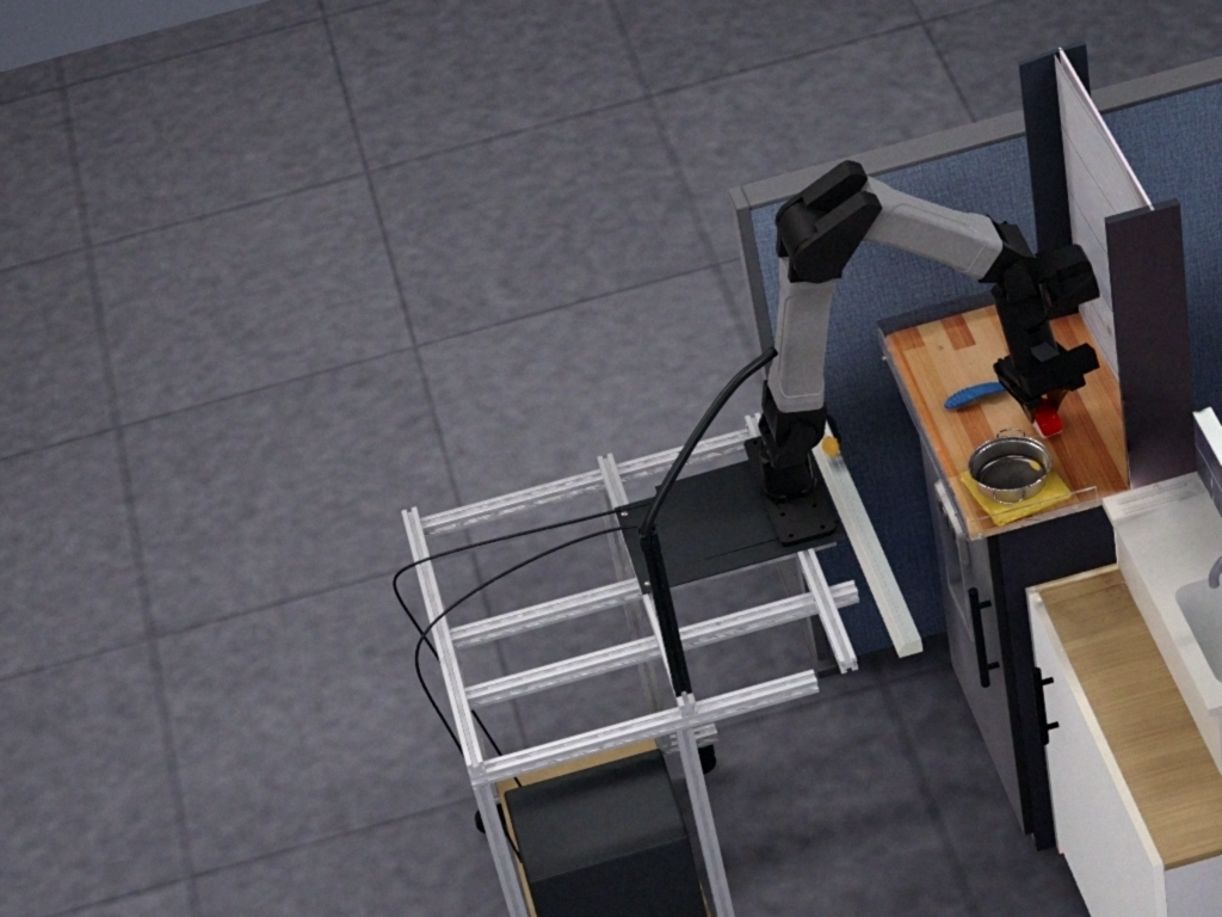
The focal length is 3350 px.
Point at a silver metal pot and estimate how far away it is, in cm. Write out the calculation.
Location: (1001, 481)
Endpoints: (982, 495), (1037, 440)
Size in pixels = √((1037 - 982)² + (495 - 440)²) = 78 px
Actual size ≈ 9.8 cm
Distance from the camera = focal length · actual size / size in pixels = 3350 · 9.8 / 78 = 420.9 cm
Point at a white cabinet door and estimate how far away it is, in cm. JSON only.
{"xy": [1109, 884], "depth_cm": 407.9}
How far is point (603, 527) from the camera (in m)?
5.02
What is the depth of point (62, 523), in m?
5.24
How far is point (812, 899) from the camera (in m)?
4.42
